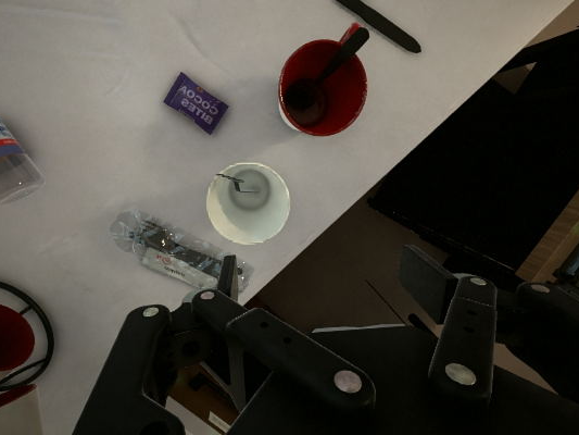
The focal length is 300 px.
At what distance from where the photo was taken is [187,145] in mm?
383

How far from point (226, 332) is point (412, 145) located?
1.329 ft

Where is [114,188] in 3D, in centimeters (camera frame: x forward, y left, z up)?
(38.4, 23.6, 3.9)

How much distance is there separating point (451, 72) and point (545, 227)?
0.710 m

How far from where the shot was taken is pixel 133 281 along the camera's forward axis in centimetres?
41.7

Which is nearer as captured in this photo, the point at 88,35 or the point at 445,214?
the point at 88,35

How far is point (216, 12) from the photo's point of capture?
0.352 metres

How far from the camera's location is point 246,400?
89 mm

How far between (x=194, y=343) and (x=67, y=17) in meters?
0.428

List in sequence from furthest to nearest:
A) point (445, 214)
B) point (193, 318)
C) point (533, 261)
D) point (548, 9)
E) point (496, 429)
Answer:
point (445, 214) → point (533, 261) → point (548, 9) → point (193, 318) → point (496, 429)

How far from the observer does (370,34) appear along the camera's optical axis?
38.0 cm

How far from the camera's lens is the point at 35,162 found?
1.193 ft

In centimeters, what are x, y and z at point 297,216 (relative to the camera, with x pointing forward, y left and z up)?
(42.4, -1.0, 0.1)

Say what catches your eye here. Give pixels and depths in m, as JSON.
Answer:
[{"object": "black spoon", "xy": [301, 100], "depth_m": 0.368}, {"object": "black plastic knife", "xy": [393, 35], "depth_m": 0.381}, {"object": "black cutlery", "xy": [204, 264], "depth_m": 0.403}, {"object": "purple wrapped candy", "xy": [189, 90], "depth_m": 0.353}]

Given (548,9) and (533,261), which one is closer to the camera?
(548,9)

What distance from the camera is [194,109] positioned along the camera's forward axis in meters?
0.358

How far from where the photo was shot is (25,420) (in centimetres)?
29.7

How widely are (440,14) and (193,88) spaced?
323 mm
